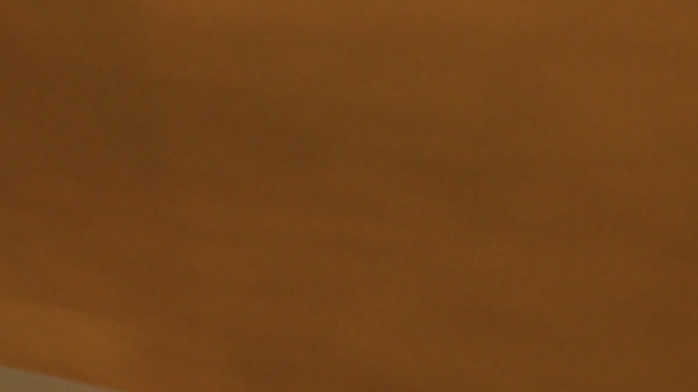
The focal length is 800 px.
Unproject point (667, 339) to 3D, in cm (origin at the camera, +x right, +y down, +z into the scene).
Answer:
(4.0, 1.8, 10.3)

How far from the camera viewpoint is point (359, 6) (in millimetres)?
91

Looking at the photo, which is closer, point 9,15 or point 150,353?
point 9,15

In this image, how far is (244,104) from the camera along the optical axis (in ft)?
0.330

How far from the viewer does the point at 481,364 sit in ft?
0.367

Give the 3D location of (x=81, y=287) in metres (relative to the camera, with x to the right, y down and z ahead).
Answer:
(-0.042, 0.014, 0.122)

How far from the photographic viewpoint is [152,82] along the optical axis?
0.334ft

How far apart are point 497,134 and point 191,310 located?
54 mm

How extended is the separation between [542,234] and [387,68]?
0.028m

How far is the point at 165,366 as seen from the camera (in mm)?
126

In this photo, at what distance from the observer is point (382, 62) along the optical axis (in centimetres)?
9.4

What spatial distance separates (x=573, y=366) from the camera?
109 millimetres

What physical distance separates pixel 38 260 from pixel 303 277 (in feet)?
0.141

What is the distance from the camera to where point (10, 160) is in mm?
113

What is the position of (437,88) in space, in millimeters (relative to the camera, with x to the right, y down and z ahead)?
(10, -12, 94)

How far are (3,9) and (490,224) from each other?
68 mm

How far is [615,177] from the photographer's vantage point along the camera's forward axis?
9.5 centimetres

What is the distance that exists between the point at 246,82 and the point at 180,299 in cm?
3.8

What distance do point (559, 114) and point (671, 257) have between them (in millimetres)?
23

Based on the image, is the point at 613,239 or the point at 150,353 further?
the point at 150,353
